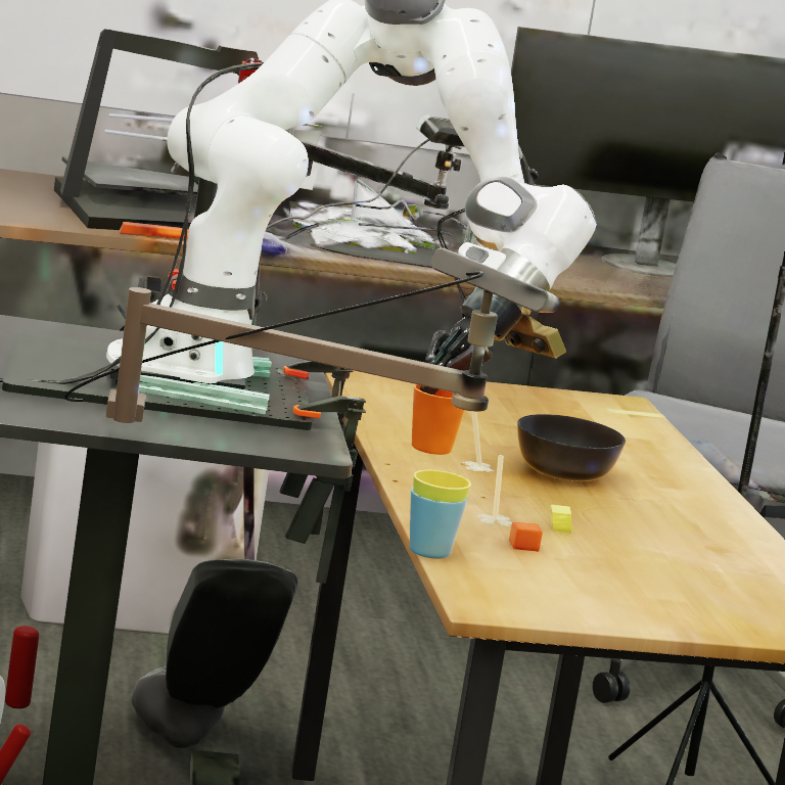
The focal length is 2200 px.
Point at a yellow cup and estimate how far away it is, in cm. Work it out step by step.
Position in the image: (445, 480)
Edges: (413, 481), (469, 490)
Apparent size = √((469 − 413)² + (490 − 481)²) = 57 px
Real size ≈ 7.5 cm
Depth = focal length × real size ÷ apparent size = 2200 × 7.5 ÷ 57 = 289.5 cm
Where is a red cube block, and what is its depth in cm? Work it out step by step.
Position in the image: (520, 530)
Edges: (510, 534), (541, 538)
Apparent size = √((541 − 510)² + (538 − 534)²) = 31 px
Real size ≈ 4.5 cm
Depth = focal length × real size ÷ apparent size = 2200 × 4.5 ÷ 31 = 319.4 cm
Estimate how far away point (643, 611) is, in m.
2.841
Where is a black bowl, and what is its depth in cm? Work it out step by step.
Position in the image: (567, 445)
Edges: (518, 440), (619, 456)
Apparent size = √((619 − 518)² + (456 − 440)²) = 102 px
Real size ≈ 15.6 cm
Depth = focal length × real size ÷ apparent size = 2200 × 15.6 ÷ 102 = 336.5 cm
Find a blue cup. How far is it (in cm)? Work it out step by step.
Position in the image: (432, 533)
Edges: (410, 520), (458, 528)
Apparent size = √((458 − 410)² + (528 − 520)²) = 49 px
Real size ≈ 6.5 cm
Depth = focal length × real size ÷ apparent size = 2200 × 6.5 ÷ 49 = 291.8 cm
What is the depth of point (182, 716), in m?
3.962
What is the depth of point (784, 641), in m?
2.812
